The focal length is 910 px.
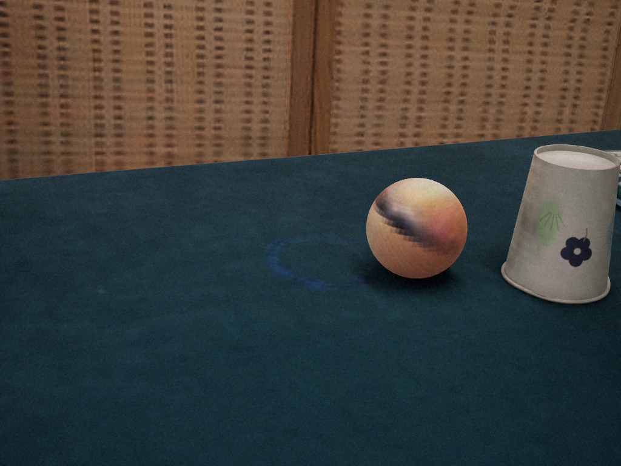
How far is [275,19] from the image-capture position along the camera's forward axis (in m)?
1.028

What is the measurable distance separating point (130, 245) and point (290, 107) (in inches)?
19.54

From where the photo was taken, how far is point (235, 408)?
44.1 centimetres

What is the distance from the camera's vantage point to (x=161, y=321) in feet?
1.700

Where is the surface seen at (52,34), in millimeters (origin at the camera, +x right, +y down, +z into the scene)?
(-259, -198, 915)

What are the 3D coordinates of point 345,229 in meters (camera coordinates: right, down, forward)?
(0.025, -0.002, 0.662)

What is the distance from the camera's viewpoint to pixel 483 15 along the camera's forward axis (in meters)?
1.153

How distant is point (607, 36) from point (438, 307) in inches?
32.97

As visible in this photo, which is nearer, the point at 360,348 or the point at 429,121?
the point at 360,348

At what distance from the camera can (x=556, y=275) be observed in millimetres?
564

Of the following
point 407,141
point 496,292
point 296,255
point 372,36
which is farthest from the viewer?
point 407,141

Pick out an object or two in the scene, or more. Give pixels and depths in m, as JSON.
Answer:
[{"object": "cream-orange ball", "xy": [409, 208], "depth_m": 0.555}, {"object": "white paper cup", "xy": [558, 272], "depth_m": 0.563}]

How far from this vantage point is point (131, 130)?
0.993 metres

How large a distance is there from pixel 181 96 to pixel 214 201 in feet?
1.108

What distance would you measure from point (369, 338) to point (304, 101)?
610mm

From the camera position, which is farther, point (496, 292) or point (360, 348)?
point (496, 292)

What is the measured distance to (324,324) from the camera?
526 millimetres

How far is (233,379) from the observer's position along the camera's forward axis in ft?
1.527
